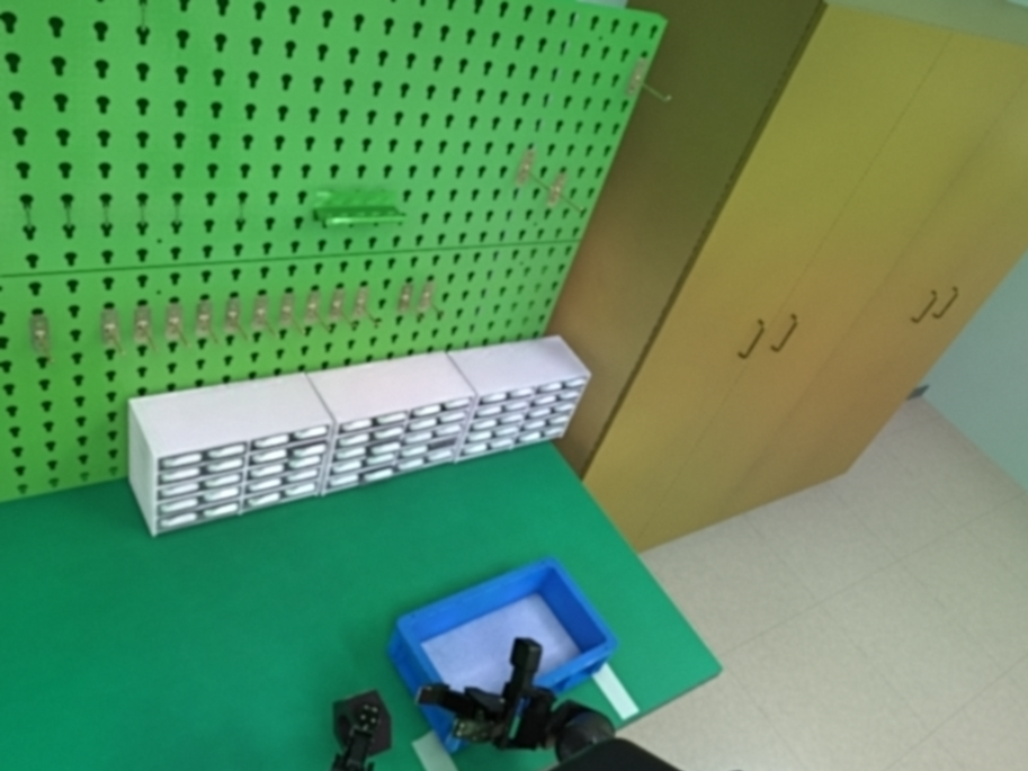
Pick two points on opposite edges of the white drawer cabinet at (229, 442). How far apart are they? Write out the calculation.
True size ≈ 26.1 cm
Endpoints: (220, 385), (241, 512)
Size in pixels = √((241 − 220)² + (512 − 385)²) = 129 px
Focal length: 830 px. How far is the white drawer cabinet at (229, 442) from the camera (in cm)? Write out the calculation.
Depth = focal length × true size ÷ size in pixels = 830 × 26.1 ÷ 129 = 167.9 cm
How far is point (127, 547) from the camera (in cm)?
153.7
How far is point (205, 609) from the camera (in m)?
1.503
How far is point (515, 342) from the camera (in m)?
2.021
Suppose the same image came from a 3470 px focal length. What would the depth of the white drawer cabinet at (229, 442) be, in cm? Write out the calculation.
Depth = focal length × true size ÷ size in pixels = 3470 × 26.1 ÷ 129 = 702.1 cm
